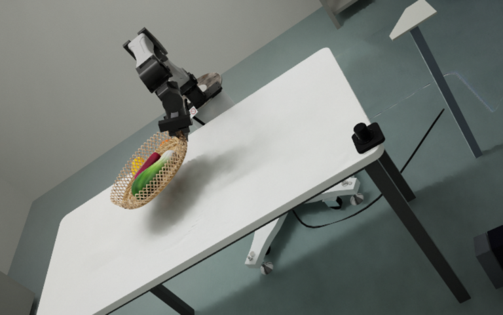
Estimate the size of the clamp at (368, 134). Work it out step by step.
Physical size ≈ 7.5 cm
Endpoints: (353, 142), (380, 128)
Apparent size = √((380 − 353)² + (142 − 128)²) = 30 px
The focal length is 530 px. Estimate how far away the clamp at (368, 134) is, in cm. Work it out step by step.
Depth = focal length × physical size ÷ apparent size = 530 × 7.5 ÷ 30 = 132.5 cm
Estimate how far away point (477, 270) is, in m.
1.765
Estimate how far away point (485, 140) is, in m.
2.101
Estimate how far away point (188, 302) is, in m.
2.488
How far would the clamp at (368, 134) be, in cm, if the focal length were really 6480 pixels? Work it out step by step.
Depth = focal length × physical size ÷ apparent size = 6480 × 7.5 ÷ 30 = 1620.0 cm
